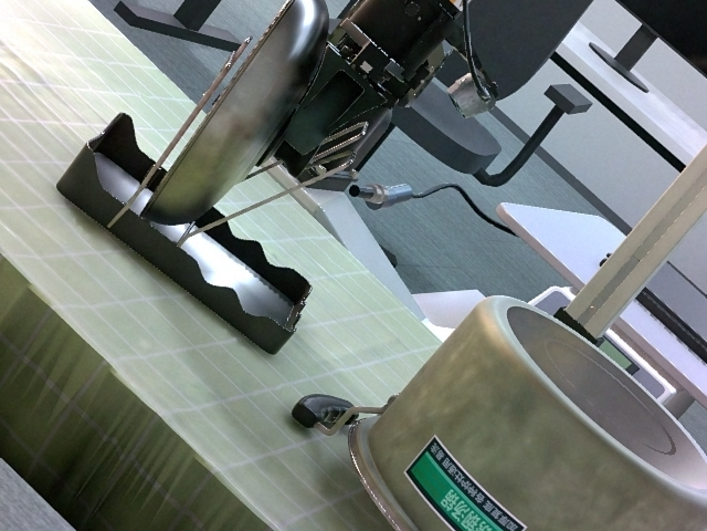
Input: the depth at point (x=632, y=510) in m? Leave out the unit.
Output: 1.149
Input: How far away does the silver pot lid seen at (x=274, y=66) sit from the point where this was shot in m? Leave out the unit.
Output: 1.297
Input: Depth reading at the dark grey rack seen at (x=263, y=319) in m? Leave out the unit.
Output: 1.352
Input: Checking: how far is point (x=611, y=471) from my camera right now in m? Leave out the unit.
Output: 1.139
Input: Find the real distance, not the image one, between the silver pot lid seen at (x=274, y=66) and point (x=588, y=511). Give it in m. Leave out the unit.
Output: 0.371
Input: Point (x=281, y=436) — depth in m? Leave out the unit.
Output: 1.249
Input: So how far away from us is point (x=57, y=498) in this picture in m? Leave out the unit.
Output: 1.163
